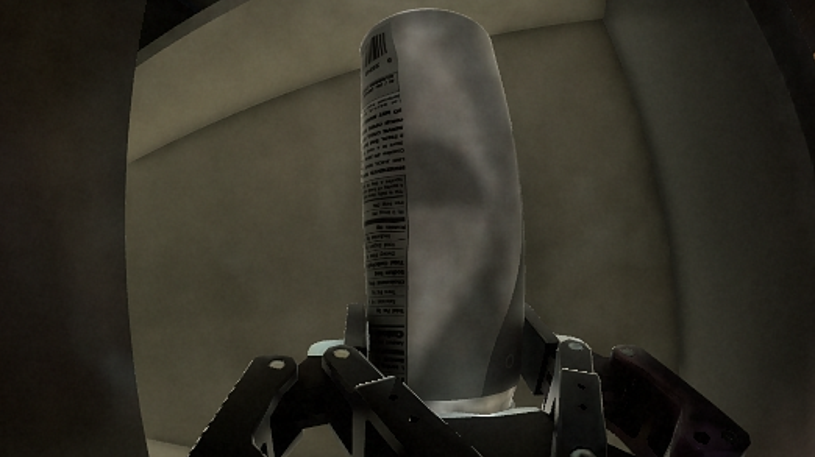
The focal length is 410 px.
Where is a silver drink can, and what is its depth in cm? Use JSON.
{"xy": [442, 350], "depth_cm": 12.8}
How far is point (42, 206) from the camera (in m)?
0.102
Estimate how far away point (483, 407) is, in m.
0.127
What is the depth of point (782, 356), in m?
0.072
